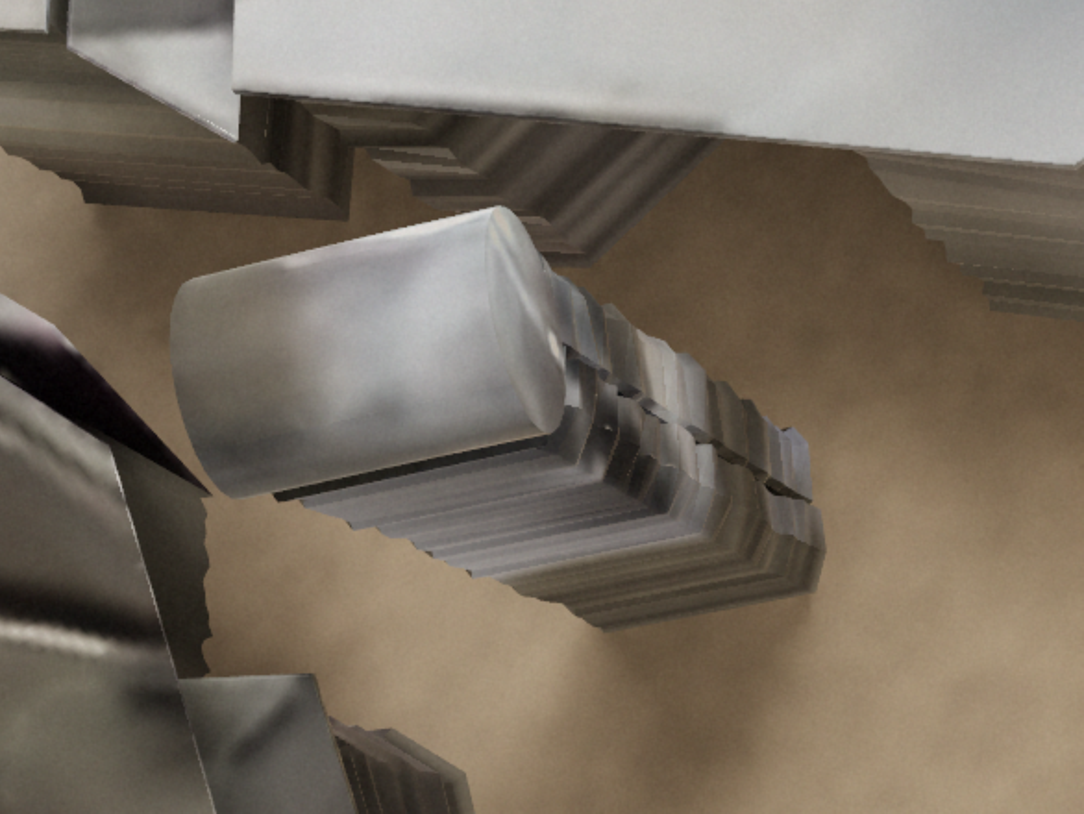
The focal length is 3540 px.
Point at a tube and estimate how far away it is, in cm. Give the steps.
Location: (263, 333)
Endpoints: (175, 394), (556, 312)
Span in pixels = √((556 − 175)² + (394 − 312)²) = 390 px
Real span ≈ 5.1 cm
Distance from the camera = focal length × real span / span in pixels = 3540 × 5.1 / 390 = 46.3 cm
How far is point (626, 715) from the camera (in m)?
0.605
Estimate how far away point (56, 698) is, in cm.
52.5
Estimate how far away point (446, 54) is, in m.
0.501
